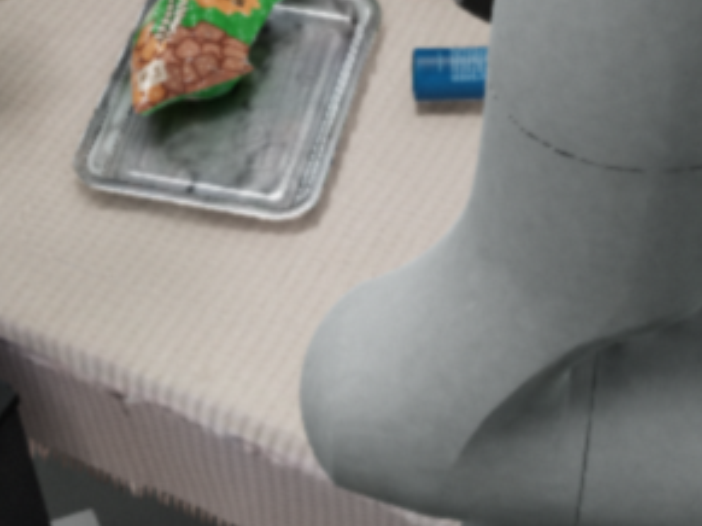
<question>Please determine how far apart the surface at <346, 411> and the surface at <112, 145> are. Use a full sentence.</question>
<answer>The real-world distance between the surface at <346, 411> and the surface at <112, 145> is approximately 651 millimetres.</answer>
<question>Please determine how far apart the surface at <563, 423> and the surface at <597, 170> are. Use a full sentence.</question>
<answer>The real-world distance between the surface at <563, 423> and the surface at <597, 170> is approximately 153 millimetres.</answer>
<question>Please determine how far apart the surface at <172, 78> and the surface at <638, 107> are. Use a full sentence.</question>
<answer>The real-world distance between the surface at <172, 78> and the surface at <638, 107> is approximately 787 millimetres.</answer>
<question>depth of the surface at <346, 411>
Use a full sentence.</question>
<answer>Relative to the camera, the surface at <346, 411> sits at a depth of 741 millimetres.</answer>
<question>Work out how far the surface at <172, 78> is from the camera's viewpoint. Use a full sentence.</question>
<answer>Looking through the camera, the surface at <172, 78> is about 1329 millimetres away.</answer>
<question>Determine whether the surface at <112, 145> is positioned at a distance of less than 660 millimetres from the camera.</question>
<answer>nope</answer>
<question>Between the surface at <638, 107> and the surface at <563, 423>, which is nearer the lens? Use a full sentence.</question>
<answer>Depth-wise, of the surface at <563, 423> and the surface at <638, 107>, the nearer is the surface at <638, 107>.</answer>
